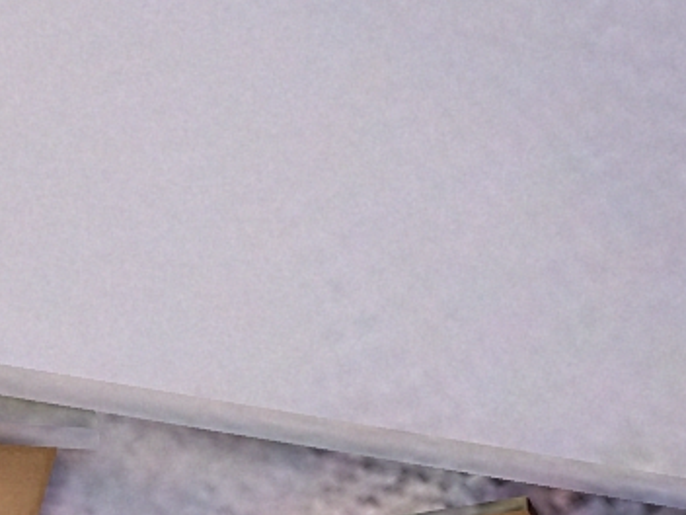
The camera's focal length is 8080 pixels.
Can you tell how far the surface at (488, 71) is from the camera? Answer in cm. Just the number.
61.8
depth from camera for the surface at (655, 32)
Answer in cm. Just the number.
62.1
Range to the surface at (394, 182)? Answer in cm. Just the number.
61.2
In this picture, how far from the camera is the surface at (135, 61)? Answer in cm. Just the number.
61.9
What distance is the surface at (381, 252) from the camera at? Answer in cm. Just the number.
60.8
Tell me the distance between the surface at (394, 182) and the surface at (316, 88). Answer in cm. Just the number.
1.1
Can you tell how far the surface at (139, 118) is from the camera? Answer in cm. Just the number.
61.6
